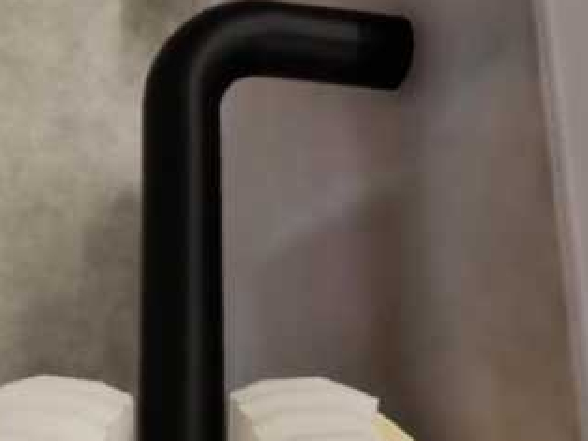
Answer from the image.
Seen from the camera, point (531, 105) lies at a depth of 3.7 inches.
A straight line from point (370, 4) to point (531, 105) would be 1.8 inches long.
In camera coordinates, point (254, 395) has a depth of 3.8 inches.
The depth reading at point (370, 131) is 5.1 inches.
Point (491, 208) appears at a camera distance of 3.9 inches.
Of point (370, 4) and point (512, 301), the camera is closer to point (512, 301).
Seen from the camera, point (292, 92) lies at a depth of 6.4 inches.
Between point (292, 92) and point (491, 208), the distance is 2.8 inches.
